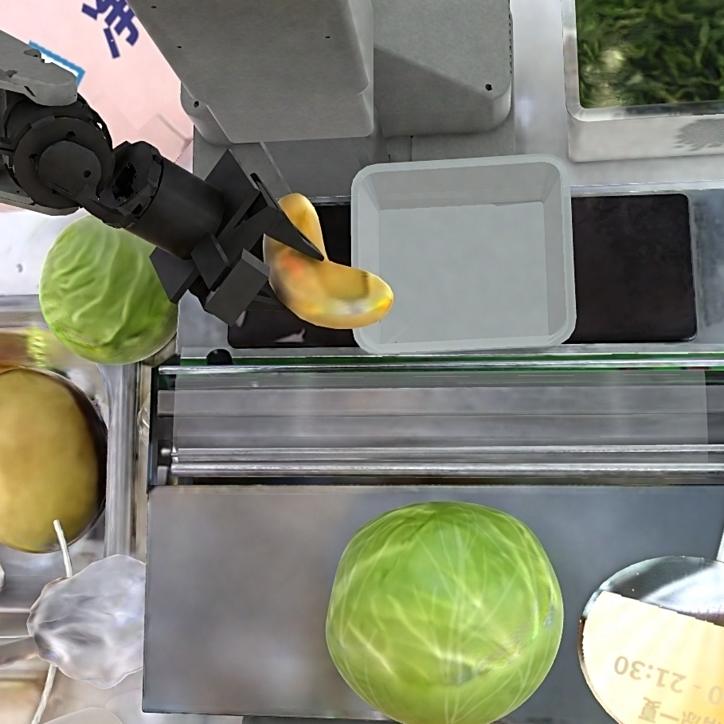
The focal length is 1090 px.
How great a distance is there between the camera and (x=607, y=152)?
1.824 meters

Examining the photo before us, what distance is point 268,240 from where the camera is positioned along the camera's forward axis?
854 millimetres

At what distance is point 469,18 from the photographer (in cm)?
153.6

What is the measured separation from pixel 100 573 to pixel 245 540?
0.599ft

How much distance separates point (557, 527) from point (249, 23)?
0.496 meters

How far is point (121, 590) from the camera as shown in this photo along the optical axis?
3.074 ft

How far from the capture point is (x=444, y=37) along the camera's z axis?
1.512 m

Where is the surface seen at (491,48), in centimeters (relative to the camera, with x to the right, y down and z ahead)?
(18.3, -44.3, 154.6)

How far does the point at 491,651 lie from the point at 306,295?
29.1 centimetres

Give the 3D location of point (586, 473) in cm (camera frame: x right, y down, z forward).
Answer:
(17.0, 8.5, 83.0)

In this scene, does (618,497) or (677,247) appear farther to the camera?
(677,247)

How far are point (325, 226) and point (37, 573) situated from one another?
1.896 ft

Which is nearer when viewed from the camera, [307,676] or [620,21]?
[307,676]

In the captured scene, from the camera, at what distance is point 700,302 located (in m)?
0.907

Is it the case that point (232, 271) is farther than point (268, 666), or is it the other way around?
point (268, 666)

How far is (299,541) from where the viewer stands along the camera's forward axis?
0.839m

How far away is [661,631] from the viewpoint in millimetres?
795
